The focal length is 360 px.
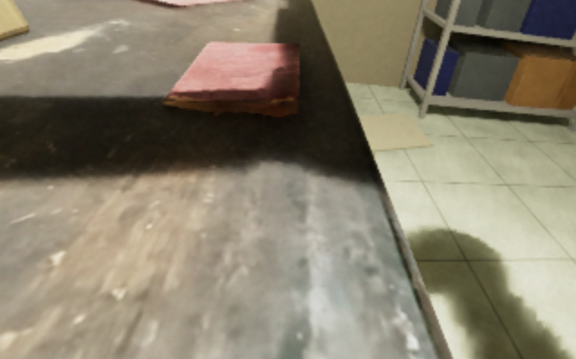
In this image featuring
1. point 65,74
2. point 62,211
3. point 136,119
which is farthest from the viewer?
point 65,74

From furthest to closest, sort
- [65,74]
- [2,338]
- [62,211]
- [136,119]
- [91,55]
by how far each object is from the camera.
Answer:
[91,55] → [65,74] → [136,119] → [62,211] → [2,338]

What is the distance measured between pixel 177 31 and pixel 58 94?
113mm

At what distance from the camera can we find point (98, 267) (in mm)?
98

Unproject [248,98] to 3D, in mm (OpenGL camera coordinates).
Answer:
(-17, 38, -162)

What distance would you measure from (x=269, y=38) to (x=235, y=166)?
0.538 feet

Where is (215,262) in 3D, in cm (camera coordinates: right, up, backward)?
(-1.8, -2.0, -10.1)

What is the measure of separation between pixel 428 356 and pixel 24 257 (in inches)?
3.84

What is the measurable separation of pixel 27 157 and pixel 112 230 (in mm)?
48

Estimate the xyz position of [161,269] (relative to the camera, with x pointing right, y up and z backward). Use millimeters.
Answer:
(-30, -20, -99)

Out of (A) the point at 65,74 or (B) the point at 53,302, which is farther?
(A) the point at 65,74

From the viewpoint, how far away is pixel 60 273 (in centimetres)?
9.6

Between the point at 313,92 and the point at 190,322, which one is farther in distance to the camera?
the point at 313,92

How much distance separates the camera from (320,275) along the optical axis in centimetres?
10.0

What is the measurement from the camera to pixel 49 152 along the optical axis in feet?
0.432

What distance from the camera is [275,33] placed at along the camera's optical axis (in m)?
0.275

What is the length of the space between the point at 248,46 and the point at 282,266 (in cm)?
16.8

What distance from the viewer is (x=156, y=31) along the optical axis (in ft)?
0.807

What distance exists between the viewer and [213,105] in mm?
164

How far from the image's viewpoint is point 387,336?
0.289 feet

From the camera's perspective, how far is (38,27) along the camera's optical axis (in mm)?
227

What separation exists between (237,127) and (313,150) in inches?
1.37

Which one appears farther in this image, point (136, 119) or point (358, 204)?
point (136, 119)
